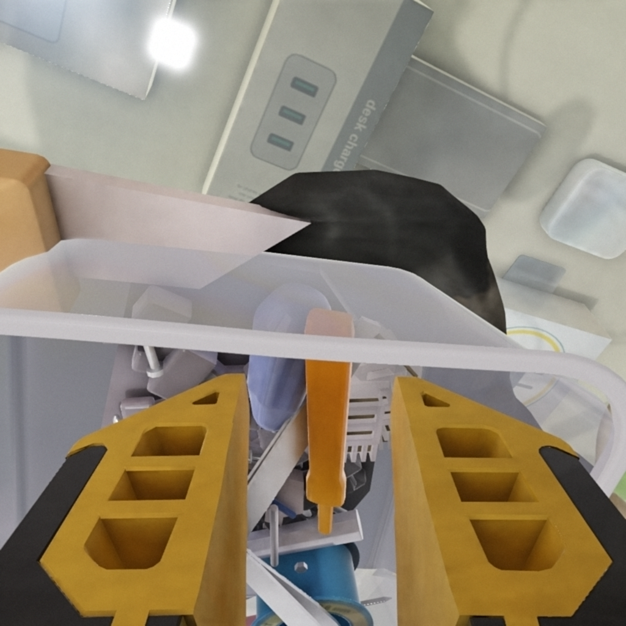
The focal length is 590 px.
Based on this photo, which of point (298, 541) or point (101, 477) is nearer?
point (101, 477)

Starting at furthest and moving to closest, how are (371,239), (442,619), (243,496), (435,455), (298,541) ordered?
(298,541) → (371,239) → (243,496) → (435,455) → (442,619)

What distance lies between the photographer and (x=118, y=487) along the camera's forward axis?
0.285 feet

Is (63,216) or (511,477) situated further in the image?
(63,216)

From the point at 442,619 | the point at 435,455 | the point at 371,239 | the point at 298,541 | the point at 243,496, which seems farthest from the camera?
the point at 298,541

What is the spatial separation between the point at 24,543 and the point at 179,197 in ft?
0.232

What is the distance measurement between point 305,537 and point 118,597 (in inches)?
4.31

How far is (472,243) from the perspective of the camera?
139 mm

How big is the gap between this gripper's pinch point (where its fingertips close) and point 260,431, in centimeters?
3.4

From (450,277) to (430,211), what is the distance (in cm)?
2.2

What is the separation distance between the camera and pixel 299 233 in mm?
134

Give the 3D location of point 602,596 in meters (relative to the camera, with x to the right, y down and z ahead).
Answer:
(0.033, 0.032, 0.067)

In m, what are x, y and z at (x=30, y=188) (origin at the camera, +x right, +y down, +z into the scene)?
(-0.052, -0.023, 0.109)

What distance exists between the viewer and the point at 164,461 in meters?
0.092

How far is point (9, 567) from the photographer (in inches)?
2.81

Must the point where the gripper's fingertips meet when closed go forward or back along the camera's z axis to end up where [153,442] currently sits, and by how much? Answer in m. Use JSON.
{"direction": "back", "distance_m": 0.025}

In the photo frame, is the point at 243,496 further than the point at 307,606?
No

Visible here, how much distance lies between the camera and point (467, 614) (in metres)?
0.064

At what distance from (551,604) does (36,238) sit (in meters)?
0.104

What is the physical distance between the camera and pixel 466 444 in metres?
0.105

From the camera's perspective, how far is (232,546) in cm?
9.6

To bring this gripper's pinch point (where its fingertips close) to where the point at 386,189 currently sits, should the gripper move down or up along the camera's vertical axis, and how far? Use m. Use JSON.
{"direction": "up", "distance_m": 0.044}

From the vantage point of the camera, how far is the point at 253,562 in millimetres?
154

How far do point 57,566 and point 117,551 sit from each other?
1.5 cm

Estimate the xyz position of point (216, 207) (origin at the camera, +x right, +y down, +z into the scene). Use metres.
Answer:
(-0.020, -0.022, 0.123)

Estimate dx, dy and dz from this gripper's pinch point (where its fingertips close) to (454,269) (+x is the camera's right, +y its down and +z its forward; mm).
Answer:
(32, -28, 14)
